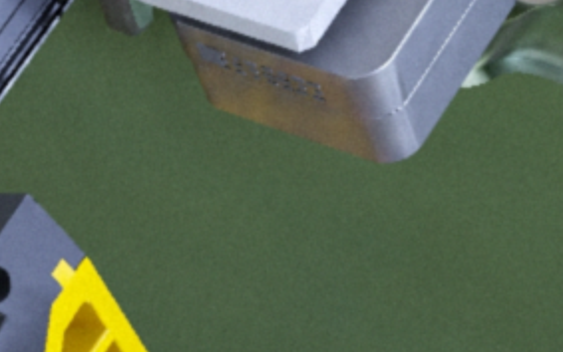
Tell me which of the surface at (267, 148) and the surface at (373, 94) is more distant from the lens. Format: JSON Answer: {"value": "surface at (267, 148)"}
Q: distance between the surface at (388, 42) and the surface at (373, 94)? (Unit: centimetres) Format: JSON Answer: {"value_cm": 0.8}
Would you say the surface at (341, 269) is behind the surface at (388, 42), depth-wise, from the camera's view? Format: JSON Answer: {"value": true}
